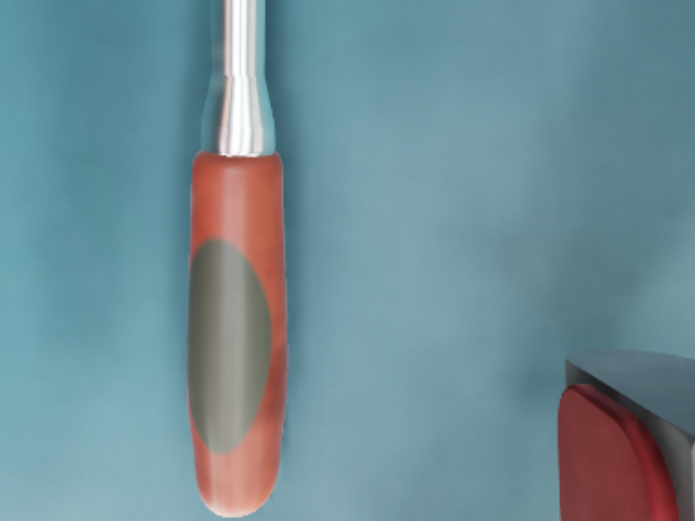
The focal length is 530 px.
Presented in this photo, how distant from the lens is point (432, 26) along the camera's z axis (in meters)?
0.11

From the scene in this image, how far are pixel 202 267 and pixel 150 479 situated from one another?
98mm

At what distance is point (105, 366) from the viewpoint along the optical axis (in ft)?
0.51

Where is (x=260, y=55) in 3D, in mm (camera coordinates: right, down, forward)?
(-17, -40, 101)

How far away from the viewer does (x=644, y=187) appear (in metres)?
0.11

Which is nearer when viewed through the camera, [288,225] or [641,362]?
[641,362]

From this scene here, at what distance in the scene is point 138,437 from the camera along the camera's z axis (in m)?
0.16

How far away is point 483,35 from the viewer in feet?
0.35

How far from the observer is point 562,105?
0.11 metres

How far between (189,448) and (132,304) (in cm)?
5.0

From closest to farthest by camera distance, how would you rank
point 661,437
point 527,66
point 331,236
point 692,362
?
point 661,437, point 692,362, point 527,66, point 331,236

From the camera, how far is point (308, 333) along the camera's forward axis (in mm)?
139

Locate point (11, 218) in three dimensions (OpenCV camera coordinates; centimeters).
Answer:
(-9.6, -1.2, 14.2)

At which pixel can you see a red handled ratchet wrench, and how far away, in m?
(242, 161), 0.102 m

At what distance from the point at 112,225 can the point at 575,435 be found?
0.12m

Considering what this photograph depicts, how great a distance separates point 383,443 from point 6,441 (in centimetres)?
13.1

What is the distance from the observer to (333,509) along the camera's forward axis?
159mm

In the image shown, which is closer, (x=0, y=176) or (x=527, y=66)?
(x=527, y=66)
